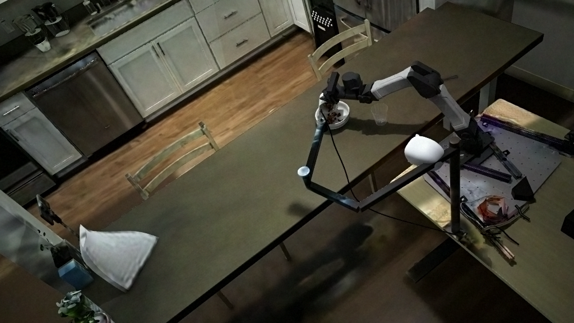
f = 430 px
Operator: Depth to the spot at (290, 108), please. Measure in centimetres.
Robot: 220 cm
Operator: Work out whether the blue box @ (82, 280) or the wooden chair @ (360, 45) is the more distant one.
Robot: the wooden chair
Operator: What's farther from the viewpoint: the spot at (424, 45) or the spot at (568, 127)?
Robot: the spot at (568, 127)
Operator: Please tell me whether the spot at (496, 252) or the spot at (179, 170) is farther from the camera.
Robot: the spot at (179, 170)
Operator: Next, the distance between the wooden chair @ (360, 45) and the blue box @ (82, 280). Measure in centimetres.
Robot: 193 cm
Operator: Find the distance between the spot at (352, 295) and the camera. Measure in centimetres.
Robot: 242 cm
